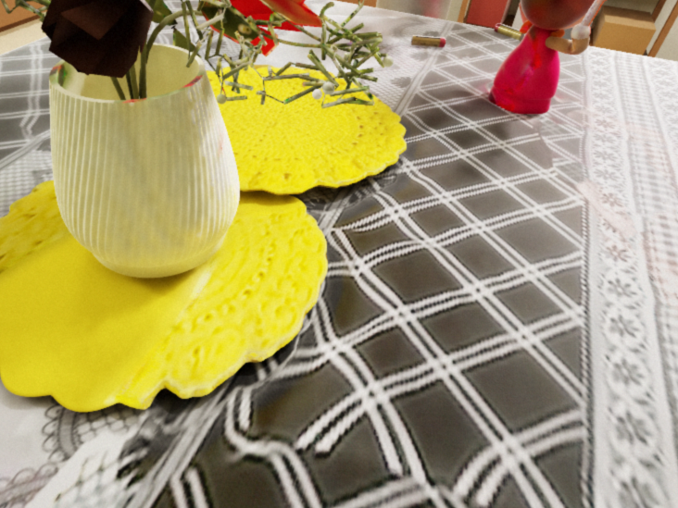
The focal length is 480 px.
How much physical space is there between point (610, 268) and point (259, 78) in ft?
1.395

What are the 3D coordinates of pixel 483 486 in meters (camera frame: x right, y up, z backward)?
(0.075, -0.123, -0.264)

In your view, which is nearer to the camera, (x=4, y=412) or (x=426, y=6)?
(x=4, y=412)

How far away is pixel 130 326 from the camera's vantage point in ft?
0.986

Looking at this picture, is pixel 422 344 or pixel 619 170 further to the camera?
pixel 619 170

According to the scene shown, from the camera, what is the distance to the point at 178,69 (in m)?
0.324

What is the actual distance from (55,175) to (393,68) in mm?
502

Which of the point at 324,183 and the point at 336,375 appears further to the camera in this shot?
the point at 324,183

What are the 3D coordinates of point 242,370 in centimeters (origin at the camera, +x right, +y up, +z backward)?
(-6.1, -7.3, -29.6)

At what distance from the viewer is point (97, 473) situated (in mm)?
240

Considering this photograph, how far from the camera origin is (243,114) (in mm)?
514

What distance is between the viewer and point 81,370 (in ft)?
0.895

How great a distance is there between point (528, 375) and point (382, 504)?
0.131 meters

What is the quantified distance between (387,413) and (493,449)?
0.060 meters

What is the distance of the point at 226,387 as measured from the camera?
0.938 feet

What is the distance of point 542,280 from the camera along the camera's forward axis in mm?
386

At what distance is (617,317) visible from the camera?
366 mm
